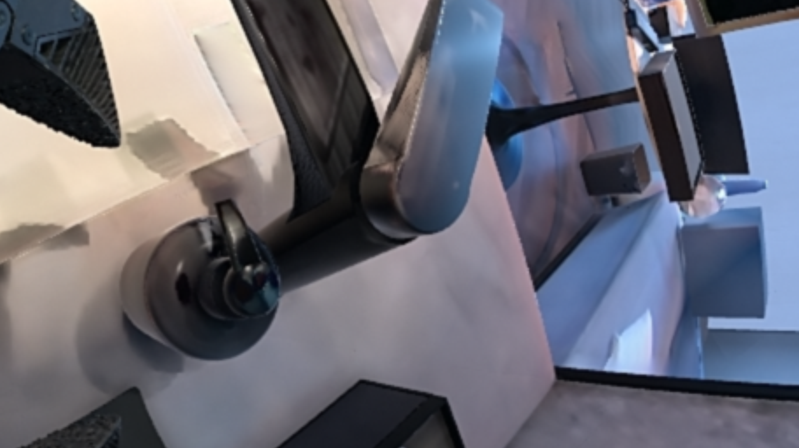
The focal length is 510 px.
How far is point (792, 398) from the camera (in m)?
0.34
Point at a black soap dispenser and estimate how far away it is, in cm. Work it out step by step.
Pixel: (172, 287)
Endpoints: (169, 229), (238, 354)
Size in pixels = sqrt((238 - 169)^2 + (354 - 229)^2) = 143 px
Real size ≈ 6.4 cm
Depth = focal length * real size / size in pixels = 510 * 6.4 / 143 = 22.8 cm
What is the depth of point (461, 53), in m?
0.20
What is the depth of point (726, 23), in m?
0.25
